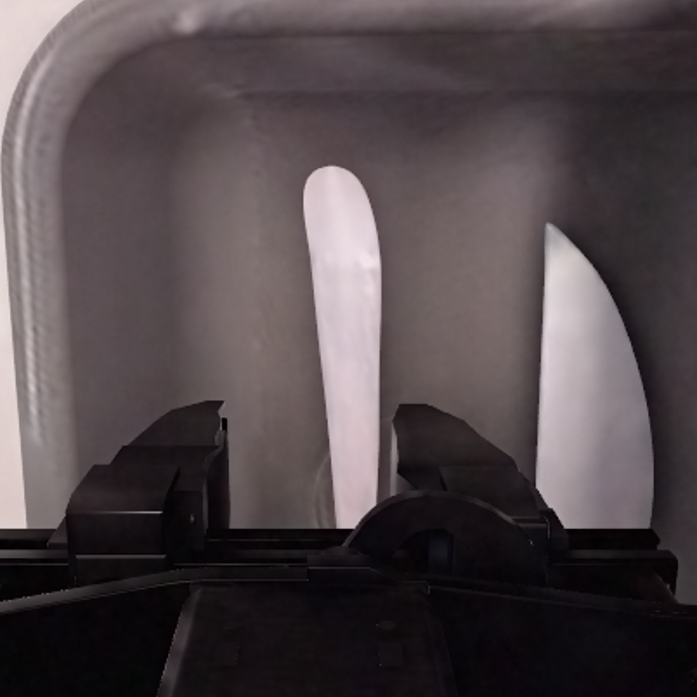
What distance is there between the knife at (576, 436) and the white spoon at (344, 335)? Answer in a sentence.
Measured point to point, the knife at (576, 436) and the white spoon at (344, 335) are 0.057 m apart.
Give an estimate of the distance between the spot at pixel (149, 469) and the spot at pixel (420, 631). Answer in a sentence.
The 3D distance between the spot at pixel (149, 469) and the spot at pixel (420, 631) comes to 0.051 m.
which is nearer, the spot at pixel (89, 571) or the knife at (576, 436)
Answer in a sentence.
Comparing the spot at pixel (89, 571) with the knife at (576, 436), the nearer to the camera is the spot at pixel (89, 571).
